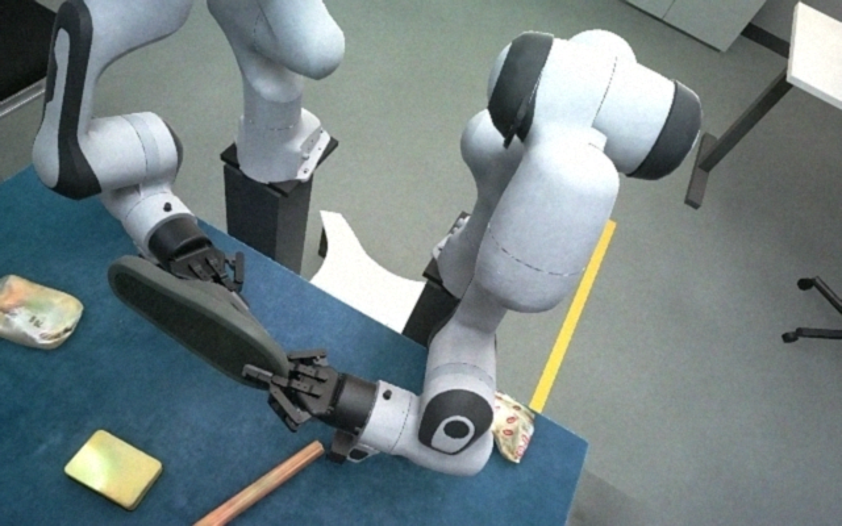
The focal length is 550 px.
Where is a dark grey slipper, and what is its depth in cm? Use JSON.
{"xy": [208, 325], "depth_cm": 71.4}
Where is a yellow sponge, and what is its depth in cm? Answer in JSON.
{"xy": [129, 479], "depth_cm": 78.8}
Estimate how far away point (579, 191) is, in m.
0.496
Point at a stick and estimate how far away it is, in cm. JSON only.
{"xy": [228, 513], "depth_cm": 80.1}
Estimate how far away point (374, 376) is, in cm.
99.8
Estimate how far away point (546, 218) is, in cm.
51.1
